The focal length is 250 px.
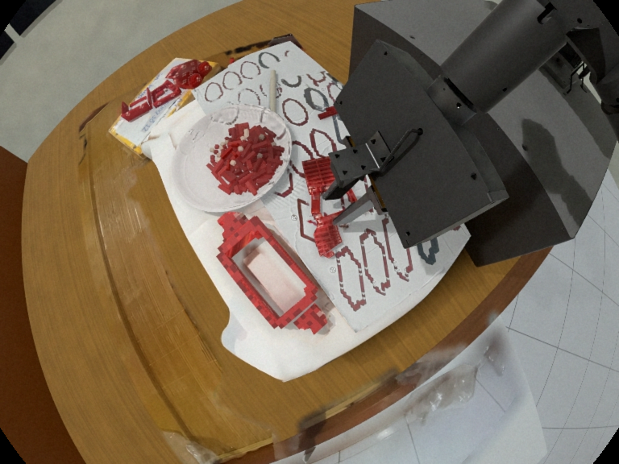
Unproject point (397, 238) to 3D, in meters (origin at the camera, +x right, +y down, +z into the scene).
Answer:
(0.108, 0.008, 0.297)

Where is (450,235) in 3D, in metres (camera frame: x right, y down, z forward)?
(0.184, 0.005, 0.295)

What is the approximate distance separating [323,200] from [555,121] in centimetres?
44.5

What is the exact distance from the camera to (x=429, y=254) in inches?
11.42

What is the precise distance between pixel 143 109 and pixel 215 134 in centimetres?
54.2

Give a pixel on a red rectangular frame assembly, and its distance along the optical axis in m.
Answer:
(235, 229), 0.289 m

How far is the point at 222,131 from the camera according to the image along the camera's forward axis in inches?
13.80

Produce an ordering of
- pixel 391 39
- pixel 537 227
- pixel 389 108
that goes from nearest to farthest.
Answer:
pixel 389 108 → pixel 537 227 → pixel 391 39

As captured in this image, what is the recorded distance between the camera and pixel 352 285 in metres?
0.286

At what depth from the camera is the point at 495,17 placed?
7.9 cm

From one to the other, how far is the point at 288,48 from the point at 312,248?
0.395 metres

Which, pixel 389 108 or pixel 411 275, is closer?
pixel 389 108

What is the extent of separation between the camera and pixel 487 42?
91mm

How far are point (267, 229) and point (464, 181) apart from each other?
0.207 metres

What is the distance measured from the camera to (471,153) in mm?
132

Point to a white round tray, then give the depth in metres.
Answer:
[197, 191], 0.326 metres

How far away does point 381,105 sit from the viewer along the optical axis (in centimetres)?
17.7

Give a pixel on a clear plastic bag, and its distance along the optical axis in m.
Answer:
(455, 391), 0.705 m

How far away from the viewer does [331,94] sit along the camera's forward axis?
362 millimetres

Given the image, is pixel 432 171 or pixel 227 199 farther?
pixel 227 199
